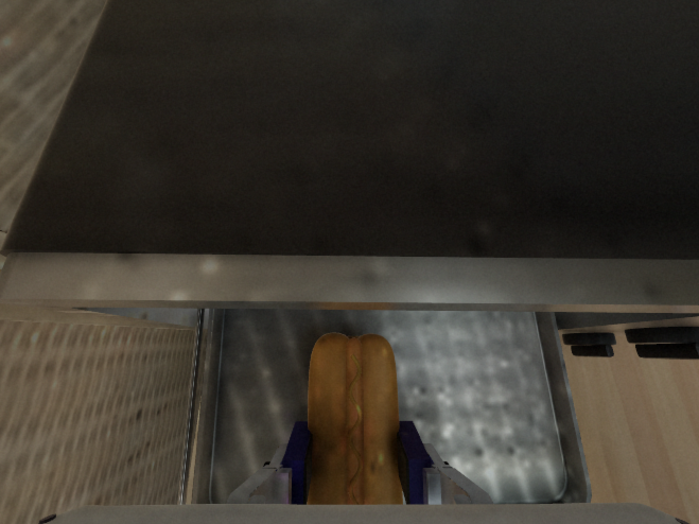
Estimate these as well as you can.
1. What's the as-the-crow-flies distance from pixel (x=185, y=489) to pixel (x=645, y=300) in metres?
0.27 m
2. Find the distance between pixel (x=645, y=300) and the camera. [metres]
0.09 m
3. Quick one: depth of pixel (x=185, y=489) in metres?
0.17 m
4. Which is further into the scene, pixel (x=589, y=492) or pixel (x=626, y=122)?
Pixel (x=589, y=492)
5. What depth would a depth sensor at the camera report for pixel (x=399, y=84) in metres?
0.11 m
6. Tell me how far into the scene pixel (x=100, y=291) sits, measured from the camera. [metres]
0.09 m
7. Would you say pixel (x=336, y=210) lies more than 0.04 m from where the camera is? Return a boolean.
True
